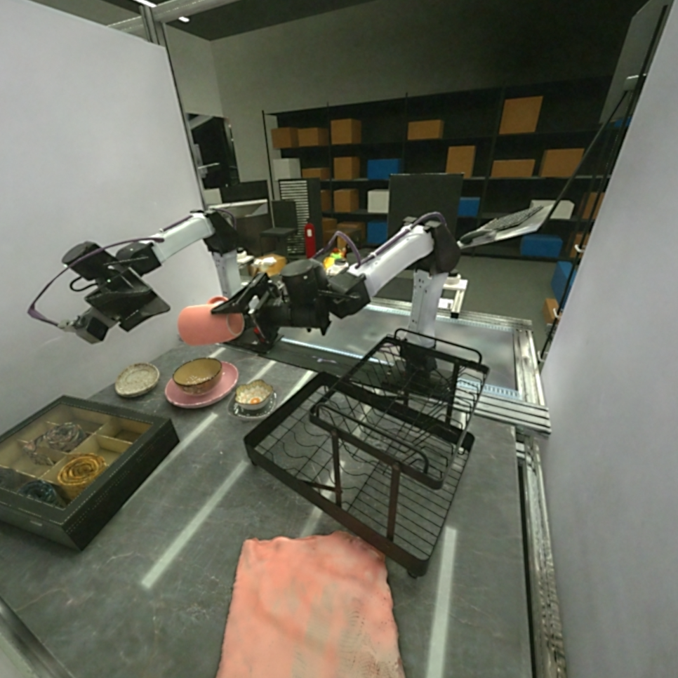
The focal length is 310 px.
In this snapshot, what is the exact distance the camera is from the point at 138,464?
0.62 meters

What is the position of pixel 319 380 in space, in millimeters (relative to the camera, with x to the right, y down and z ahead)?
(-54, 112, 843)

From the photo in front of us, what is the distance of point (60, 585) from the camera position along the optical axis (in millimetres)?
495

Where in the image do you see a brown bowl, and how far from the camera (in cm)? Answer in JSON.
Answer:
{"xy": [202, 374], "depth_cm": 92.7}

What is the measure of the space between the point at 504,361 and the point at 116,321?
3.454 feet

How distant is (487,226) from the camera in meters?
1.06

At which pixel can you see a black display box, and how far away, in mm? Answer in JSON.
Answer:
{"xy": [50, 493], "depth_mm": 547}

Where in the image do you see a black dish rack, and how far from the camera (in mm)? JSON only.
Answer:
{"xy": [324, 378], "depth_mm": 846}

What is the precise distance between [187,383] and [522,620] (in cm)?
87.4

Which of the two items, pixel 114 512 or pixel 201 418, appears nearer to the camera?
pixel 114 512

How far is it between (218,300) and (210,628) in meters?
0.55

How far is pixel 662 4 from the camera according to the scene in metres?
0.65

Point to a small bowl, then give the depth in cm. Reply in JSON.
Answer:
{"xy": [256, 399], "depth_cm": 84.0}

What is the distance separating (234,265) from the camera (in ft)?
3.06

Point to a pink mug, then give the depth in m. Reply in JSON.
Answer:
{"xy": [195, 333], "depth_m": 0.583}

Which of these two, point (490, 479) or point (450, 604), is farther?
point (490, 479)

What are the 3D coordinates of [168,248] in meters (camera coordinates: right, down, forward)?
(-0.424, -0.226, 0.749)

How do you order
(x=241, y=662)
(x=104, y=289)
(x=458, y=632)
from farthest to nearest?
1. (x=104, y=289)
2. (x=458, y=632)
3. (x=241, y=662)

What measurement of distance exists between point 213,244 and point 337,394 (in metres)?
0.56

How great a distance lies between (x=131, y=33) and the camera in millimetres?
1007

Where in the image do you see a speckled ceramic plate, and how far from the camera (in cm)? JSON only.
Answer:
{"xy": [130, 383], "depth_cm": 91.5}

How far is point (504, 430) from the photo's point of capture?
0.74 m

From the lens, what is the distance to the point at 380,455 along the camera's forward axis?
0.40 metres
